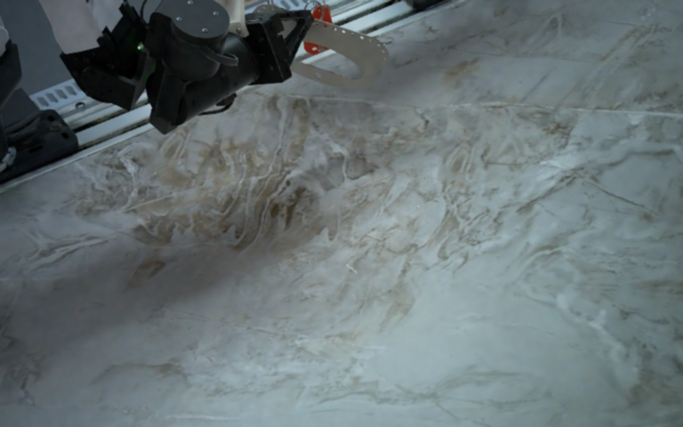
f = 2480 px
- Give me the depth of the grey key holder at x=370, y=56. Answer in m. Roughly is fine.
- Roughly 2.5 metres
- distance from camera to point x=146, y=142 (m)? Roughly is fine.
- Roughly 2.6 metres
- How far does point x=129, y=28 sit from point x=65, y=321 (m)? Roughly is fine.
- Roughly 0.3 metres
- distance from camera to point x=138, y=75 (m)? Roughly is fine.
- Roughly 2.4 metres
